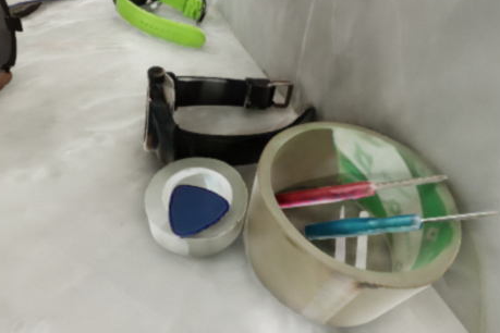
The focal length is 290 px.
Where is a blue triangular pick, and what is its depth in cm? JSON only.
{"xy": [202, 213], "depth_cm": 13.8}
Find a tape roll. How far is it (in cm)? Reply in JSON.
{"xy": [206, 241], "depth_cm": 13.4}
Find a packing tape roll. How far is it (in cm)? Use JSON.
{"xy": [300, 155], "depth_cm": 15.9}
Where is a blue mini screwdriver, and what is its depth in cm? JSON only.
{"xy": [328, 229], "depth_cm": 14.4}
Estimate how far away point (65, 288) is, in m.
0.129
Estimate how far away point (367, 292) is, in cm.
9.8
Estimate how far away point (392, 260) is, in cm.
15.2
